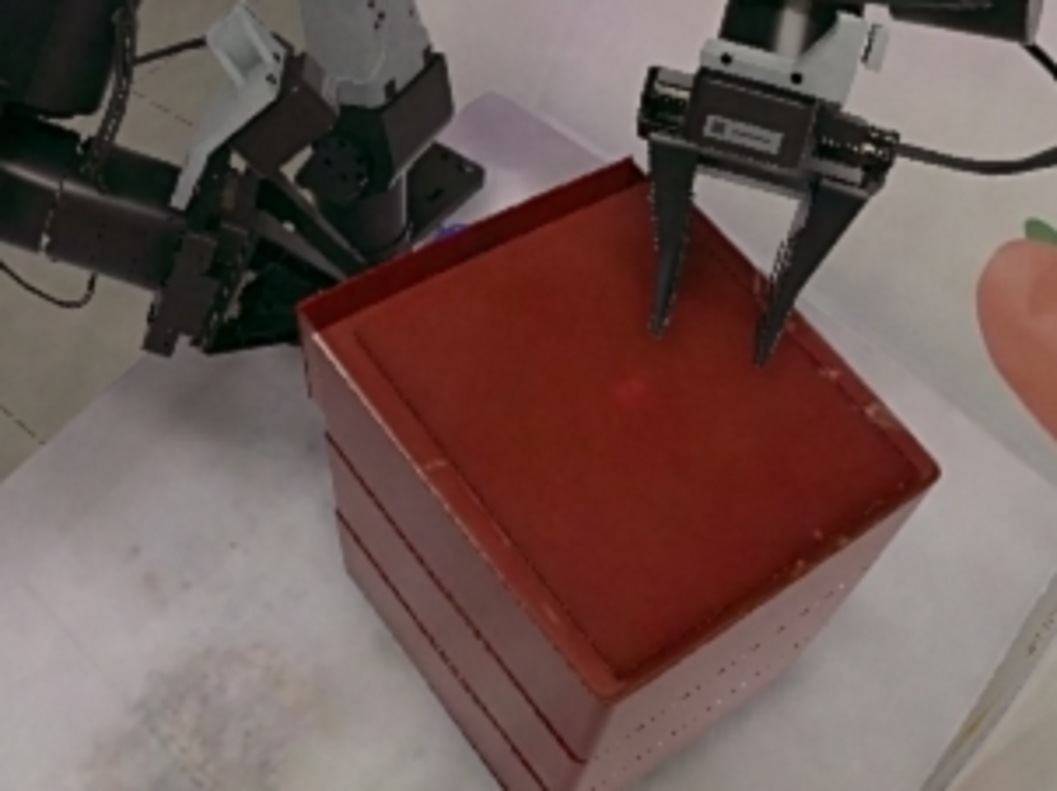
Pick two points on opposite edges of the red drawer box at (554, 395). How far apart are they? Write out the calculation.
True size ≈ 26.4 cm
Edge pixels: (437, 232), (764, 688)
Size in the image = sqrt((764 - 437)^2 + (688 - 232)^2) = 561 px
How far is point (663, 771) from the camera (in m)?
0.593
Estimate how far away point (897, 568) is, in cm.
67.1
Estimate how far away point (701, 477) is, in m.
0.428
